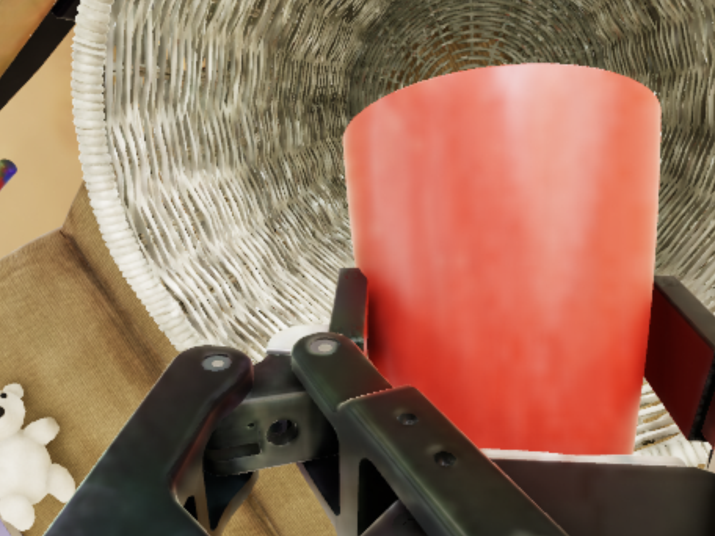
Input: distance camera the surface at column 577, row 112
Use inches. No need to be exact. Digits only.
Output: 5
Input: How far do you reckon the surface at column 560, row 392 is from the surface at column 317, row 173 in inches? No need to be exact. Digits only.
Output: 12
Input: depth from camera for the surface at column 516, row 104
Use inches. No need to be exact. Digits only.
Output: 5
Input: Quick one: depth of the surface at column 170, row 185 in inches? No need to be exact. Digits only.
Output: 11
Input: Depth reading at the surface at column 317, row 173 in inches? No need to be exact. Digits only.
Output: 16
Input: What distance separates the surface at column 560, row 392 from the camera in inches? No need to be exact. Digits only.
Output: 5
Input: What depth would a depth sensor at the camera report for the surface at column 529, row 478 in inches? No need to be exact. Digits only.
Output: 3
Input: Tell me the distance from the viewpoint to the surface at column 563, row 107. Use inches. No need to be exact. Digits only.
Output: 5
